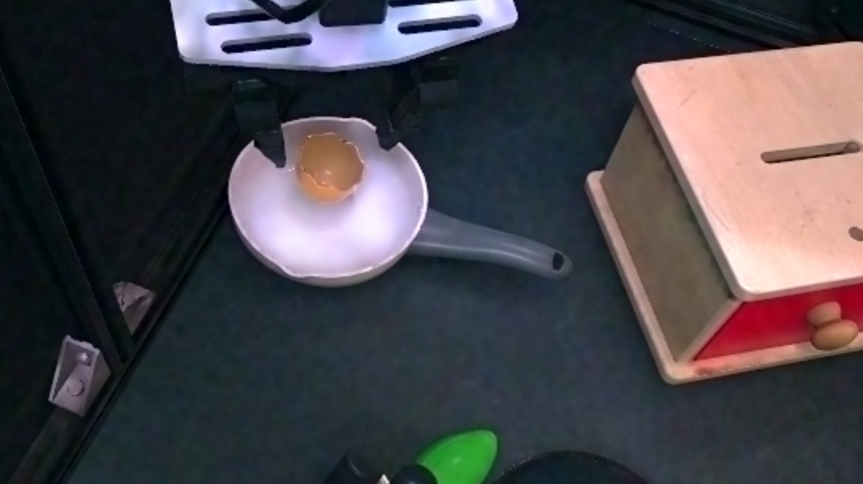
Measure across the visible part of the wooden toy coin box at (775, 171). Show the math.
Actual span ≈ 17.6 cm
Opposite edges: (728, 54), (849, 352)
Span in pixels = sqrt((849 - 728)^2 + (352 - 54)^2) = 322 px
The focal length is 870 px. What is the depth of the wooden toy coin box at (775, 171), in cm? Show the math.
Distance = focal length * actual span / span in pixels = 870 * 17.6 / 322 = 47.6 cm
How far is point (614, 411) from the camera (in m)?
0.493
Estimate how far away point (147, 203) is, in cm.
48.0
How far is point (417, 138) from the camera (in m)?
0.584
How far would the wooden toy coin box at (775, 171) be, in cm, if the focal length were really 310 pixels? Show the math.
Distance = focal length * actual span / span in pixels = 310 * 17.6 / 322 = 16.9 cm
